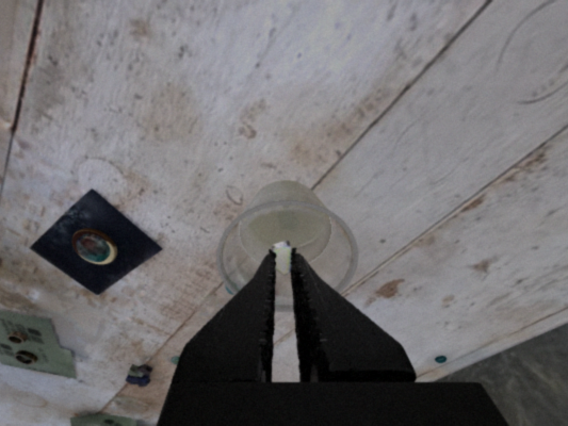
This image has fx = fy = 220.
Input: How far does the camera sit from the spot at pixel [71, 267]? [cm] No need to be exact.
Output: 22 centimeters
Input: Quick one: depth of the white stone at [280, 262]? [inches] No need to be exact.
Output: 5 inches
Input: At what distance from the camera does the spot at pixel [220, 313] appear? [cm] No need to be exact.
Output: 7 centimeters
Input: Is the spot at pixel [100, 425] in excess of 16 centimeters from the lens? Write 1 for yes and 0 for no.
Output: 1
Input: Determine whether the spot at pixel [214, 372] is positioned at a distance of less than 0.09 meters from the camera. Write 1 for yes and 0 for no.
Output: 1
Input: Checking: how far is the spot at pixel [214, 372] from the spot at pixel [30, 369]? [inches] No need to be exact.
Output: 19 inches
